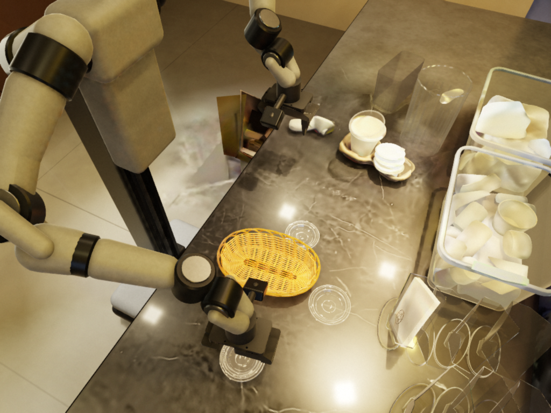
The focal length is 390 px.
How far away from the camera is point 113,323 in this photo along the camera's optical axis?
1712 millimetres

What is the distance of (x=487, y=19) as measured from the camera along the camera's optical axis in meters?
1.619

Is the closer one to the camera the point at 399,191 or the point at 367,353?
the point at 367,353

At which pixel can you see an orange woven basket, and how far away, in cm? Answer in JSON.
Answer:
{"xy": [234, 267], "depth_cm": 91.2}

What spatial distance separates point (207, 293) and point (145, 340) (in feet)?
0.956

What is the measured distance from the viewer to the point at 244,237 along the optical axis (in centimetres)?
92.9

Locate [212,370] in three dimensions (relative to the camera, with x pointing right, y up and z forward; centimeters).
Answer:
(-12.6, -32.7, 77.9)

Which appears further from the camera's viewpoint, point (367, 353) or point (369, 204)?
point (369, 204)

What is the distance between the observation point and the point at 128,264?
569 mm

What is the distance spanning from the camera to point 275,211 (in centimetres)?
101.8

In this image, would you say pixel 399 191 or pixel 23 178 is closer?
pixel 23 178

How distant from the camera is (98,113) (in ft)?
2.763

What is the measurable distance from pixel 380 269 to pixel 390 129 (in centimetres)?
49.8

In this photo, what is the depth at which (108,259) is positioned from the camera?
56.2 centimetres

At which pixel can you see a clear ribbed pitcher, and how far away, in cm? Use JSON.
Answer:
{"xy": [429, 110], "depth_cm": 101.2}

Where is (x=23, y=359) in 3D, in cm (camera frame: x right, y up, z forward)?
(-104.1, -63.3, 161.8)

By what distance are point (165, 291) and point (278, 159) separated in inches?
19.07

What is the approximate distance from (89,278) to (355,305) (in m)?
1.442

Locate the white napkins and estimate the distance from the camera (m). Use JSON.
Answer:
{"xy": [415, 309], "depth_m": 0.750}

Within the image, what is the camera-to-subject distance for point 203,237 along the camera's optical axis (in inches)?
38.10

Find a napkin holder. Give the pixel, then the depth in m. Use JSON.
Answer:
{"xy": [389, 335], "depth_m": 0.817}
